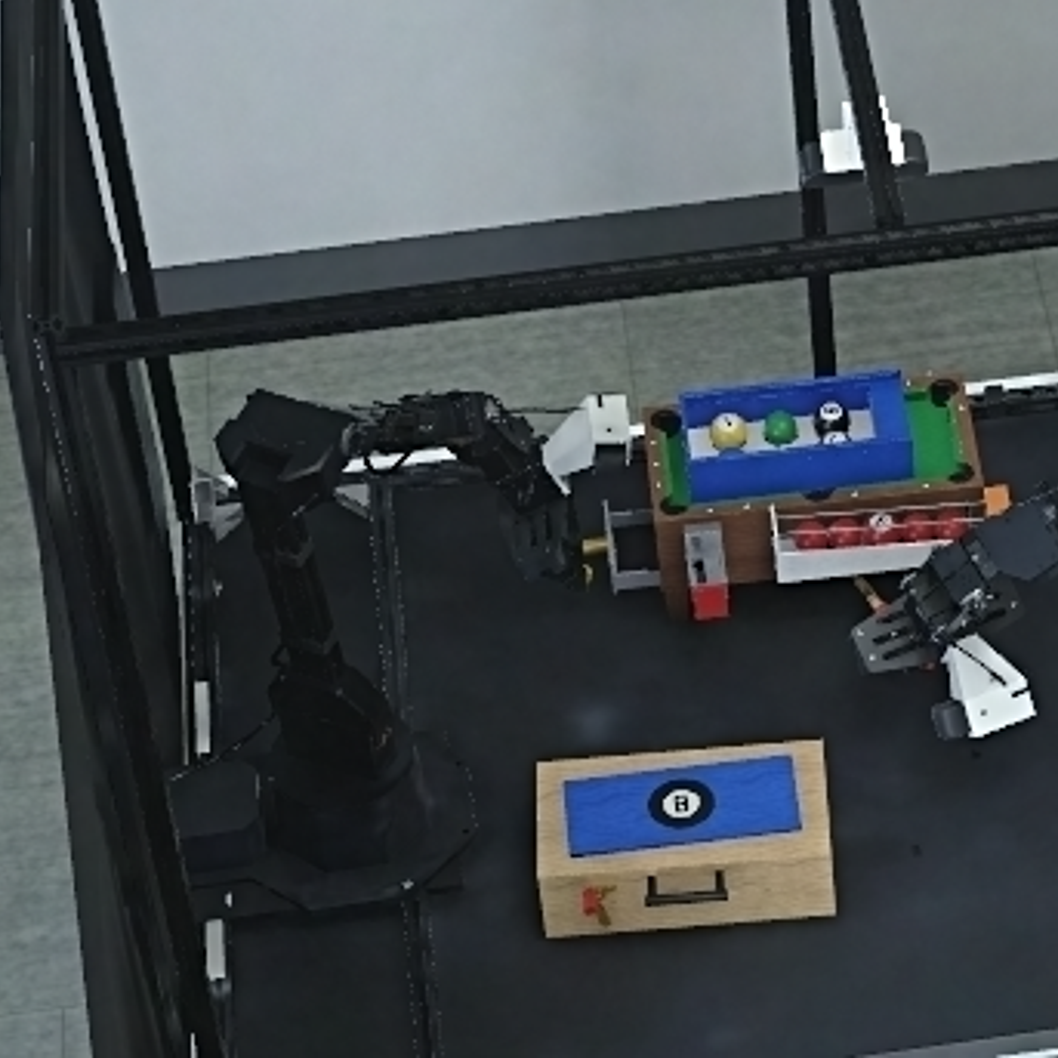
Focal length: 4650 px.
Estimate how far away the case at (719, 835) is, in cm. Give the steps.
Actual size ≈ 24.3 cm
Opposite edges: (537, 850), (829, 827)
Apparent size = sqrt((829 - 537)^2 + (850 - 827)^2) = 293 px
Distance from the camera = focal length * actual size / apparent size = 4650 * 24.3 / 293 = 385.6 cm
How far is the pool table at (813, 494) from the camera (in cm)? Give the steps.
Actual size ≈ 34.7 cm
Opposite edges: (604, 521), (980, 474)
Apparent size = sqrt((980 - 604)^2 + (521 - 474)^2) = 379 px
Distance from the camera = focal length * actual size / apparent size = 4650 * 34.7 / 379 = 425.7 cm
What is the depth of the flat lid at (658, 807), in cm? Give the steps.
Actual size ≈ 19.3 cm
Opposite edges: (565, 819), (795, 792)
Apparent size = sqrt((795 - 565)^2 + (819 - 792)^2) = 232 px
Distance from the camera = focal length * actual size / apparent size = 4650 * 19.3 / 232 = 386.8 cm
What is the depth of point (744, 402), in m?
4.132
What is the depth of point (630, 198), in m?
5.570
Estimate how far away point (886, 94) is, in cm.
551.7
